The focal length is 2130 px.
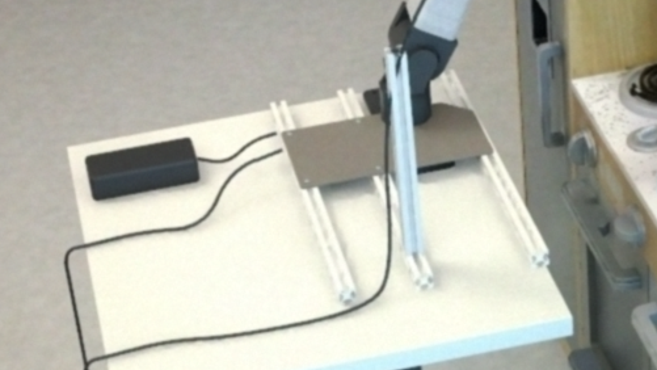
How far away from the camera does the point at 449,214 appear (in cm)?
242.6

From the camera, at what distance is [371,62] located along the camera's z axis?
412.6 cm

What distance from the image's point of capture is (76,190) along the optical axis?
2.547m

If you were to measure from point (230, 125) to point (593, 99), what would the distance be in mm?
477

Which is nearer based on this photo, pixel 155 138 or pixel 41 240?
pixel 155 138

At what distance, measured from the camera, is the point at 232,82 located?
411.3 cm

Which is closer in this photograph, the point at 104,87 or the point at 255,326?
the point at 255,326

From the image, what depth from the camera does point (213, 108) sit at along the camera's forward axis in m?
4.035

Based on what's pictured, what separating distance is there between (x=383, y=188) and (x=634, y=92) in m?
0.447

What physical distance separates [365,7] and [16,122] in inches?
29.76

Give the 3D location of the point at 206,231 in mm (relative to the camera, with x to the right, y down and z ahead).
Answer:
(-140, 53, 2445)

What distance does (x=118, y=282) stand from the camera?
2.375 metres

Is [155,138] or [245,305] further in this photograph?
[155,138]

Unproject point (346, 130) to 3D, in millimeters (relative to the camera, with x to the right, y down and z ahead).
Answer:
(22, -65, 2559)

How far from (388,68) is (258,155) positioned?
1.341 feet

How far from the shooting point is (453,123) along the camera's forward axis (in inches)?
100.34

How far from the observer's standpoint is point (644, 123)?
105.72 inches
